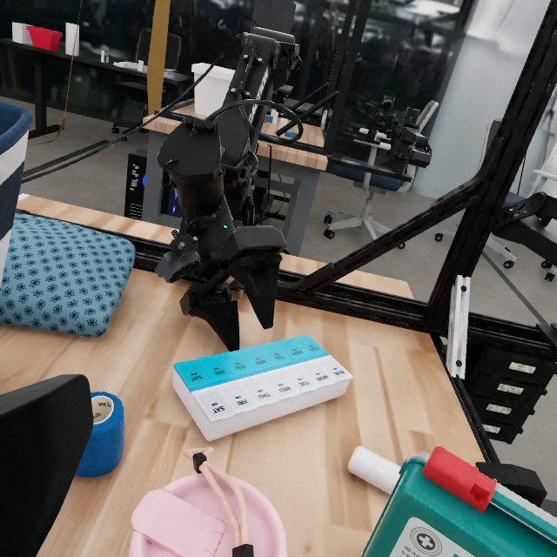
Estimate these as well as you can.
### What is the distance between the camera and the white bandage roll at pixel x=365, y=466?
423 millimeters

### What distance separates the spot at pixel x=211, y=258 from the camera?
514 millimeters

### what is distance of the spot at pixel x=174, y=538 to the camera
260 millimeters

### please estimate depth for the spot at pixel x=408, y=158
1709 millimeters

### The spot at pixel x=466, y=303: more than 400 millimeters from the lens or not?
yes

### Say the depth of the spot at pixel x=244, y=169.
556 millimeters

